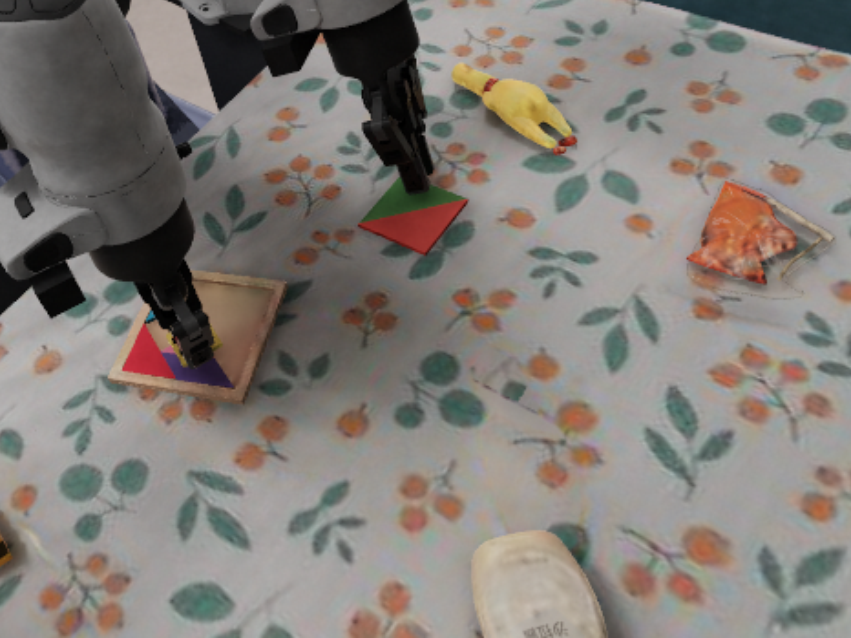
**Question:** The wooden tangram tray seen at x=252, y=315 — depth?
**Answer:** 81.9 cm, roughly.

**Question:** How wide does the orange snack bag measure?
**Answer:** 7.7 cm

